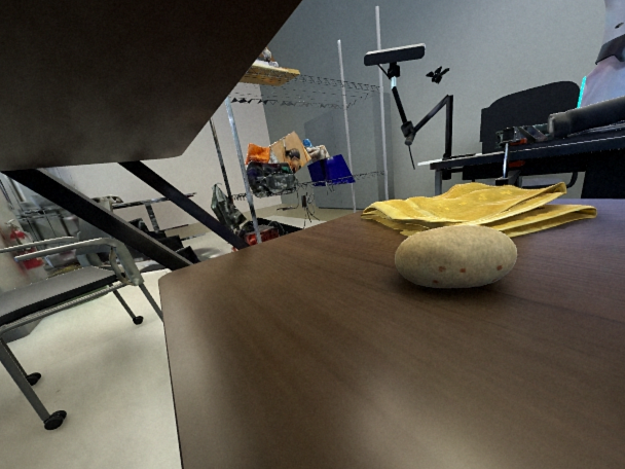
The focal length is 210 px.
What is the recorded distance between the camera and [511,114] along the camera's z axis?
1460 millimetres

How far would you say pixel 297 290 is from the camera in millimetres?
153

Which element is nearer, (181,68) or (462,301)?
(181,68)

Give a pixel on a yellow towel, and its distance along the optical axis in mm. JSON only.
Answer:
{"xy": [477, 210], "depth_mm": 228}

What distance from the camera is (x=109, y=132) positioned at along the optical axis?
110 millimetres

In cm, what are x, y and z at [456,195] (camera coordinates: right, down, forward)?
(21.1, -5.4, 30.5)

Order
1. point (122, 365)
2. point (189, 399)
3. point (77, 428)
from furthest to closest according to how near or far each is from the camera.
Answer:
1. point (122, 365)
2. point (77, 428)
3. point (189, 399)

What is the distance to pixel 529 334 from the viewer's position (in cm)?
8.9

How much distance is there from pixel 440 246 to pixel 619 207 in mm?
274

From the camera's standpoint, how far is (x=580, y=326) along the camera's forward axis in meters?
0.089

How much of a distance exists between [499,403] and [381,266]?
0.349 ft

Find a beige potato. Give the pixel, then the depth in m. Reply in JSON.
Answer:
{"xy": [426, 257], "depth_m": 0.122}

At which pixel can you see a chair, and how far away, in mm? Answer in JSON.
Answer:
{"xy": [48, 296], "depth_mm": 850}

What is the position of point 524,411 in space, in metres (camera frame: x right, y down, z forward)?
(0.065, 0.055, 0.063)

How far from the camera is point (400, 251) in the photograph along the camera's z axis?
136 mm

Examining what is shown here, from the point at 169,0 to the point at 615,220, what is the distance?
1.111ft

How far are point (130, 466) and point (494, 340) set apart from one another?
3.638 ft

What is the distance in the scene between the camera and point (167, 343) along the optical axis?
0.391 feet

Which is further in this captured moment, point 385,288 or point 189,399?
point 385,288

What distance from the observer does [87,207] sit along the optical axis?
0.188m
